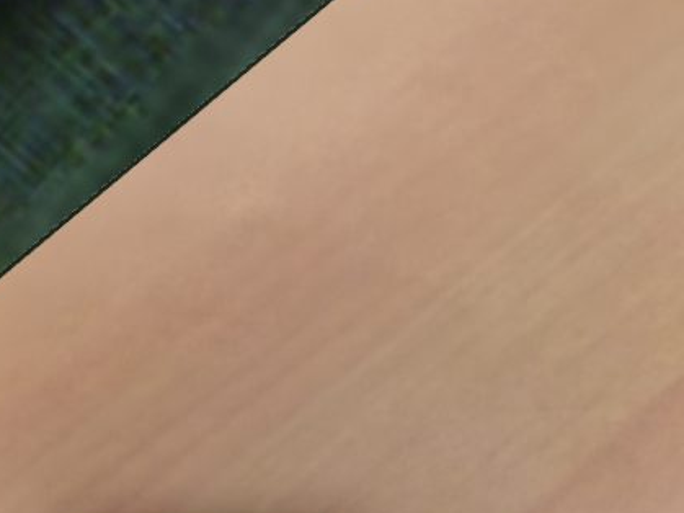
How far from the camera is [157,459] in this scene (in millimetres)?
149

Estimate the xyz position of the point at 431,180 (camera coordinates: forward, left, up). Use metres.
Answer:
(0.151, -0.013, 0.011)

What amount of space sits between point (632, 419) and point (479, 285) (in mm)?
27

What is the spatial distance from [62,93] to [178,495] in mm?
502

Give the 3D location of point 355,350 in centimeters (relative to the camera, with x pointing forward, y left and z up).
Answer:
(15.0, -0.2, -1.3)

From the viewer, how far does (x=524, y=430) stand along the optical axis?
0.15 metres

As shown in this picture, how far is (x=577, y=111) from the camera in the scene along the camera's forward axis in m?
0.15

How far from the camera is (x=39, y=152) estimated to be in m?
0.61

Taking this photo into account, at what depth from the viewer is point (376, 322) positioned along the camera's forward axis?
150 millimetres

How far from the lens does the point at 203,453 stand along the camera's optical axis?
14.9 centimetres

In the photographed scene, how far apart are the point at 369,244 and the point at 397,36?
0.03 meters

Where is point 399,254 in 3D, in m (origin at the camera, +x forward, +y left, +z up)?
(0.150, -0.008, 0.000)

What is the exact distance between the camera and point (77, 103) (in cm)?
61.2

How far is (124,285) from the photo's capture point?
0.491 ft

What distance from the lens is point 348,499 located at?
0.15 m

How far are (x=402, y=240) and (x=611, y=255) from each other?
29mm
